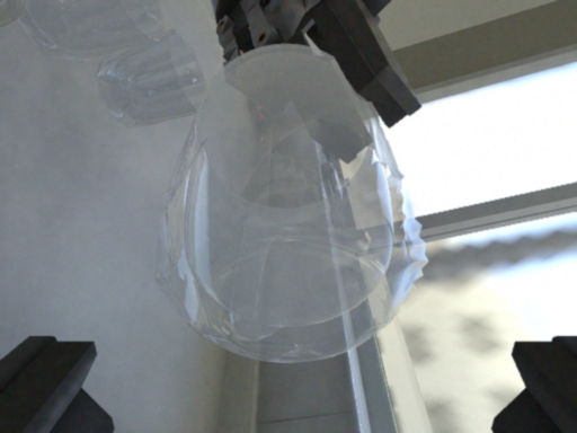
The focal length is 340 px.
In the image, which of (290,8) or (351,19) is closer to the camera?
(351,19)

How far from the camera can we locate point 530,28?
149.8 centimetres

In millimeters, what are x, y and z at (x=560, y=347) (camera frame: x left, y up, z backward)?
(-48, -23, -59)

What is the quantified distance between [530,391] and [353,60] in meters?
0.097

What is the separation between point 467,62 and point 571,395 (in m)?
1.685

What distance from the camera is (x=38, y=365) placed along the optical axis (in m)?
0.055

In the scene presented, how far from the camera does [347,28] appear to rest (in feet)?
0.372

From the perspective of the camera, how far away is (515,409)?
6.4 centimetres

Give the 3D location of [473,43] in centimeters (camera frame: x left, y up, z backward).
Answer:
(-85.0, 79.4, -155.5)

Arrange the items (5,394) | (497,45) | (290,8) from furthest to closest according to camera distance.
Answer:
1. (497,45)
2. (290,8)
3. (5,394)

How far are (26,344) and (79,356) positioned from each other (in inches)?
0.41

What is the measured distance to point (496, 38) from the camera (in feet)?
4.989

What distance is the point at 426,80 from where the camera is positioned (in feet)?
4.610

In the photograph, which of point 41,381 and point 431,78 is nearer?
point 41,381

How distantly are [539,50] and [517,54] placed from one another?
72 mm

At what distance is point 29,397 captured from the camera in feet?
0.163

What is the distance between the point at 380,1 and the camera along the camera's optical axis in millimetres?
137

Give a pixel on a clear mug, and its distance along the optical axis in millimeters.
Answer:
[292,178], 64 millimeters
